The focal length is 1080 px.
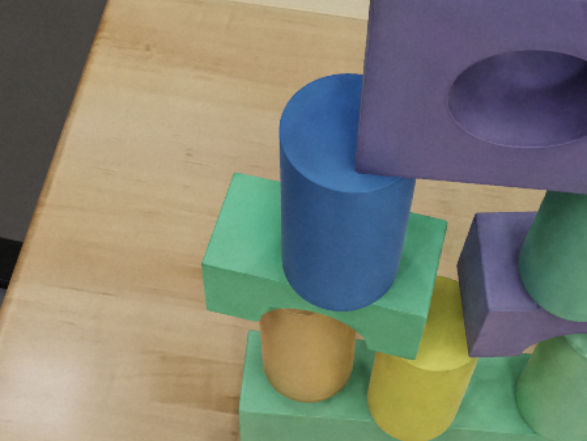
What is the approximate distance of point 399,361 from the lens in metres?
0.377

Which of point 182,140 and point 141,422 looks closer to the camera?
point 141,422

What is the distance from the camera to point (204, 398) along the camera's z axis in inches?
20.65

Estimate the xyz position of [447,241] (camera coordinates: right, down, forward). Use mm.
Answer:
(82, 11, 574)

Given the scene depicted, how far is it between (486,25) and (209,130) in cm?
39.9

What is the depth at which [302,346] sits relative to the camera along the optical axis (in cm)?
39.8

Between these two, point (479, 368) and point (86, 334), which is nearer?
point (479, 368)

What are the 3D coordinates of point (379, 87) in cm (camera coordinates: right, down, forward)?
(2.0, -3.0, 24.4)

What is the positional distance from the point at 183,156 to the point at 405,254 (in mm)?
272

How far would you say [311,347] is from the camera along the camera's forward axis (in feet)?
1.307

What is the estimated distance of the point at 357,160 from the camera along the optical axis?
0.271m

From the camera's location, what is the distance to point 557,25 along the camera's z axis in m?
0.218

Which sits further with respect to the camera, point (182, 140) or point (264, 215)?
point (182, 140)

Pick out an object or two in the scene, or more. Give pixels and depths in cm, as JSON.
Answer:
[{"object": "purple block", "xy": [477, 79], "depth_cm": 26.5}, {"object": "green block", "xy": [553, 401], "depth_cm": 41.0}, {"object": "blue cylinder block", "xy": [340, 242], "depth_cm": 29.9}]

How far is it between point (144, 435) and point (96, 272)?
93 mm

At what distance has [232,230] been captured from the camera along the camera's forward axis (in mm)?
354

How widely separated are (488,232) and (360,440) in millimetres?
141

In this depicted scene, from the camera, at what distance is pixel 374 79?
0.241 metres
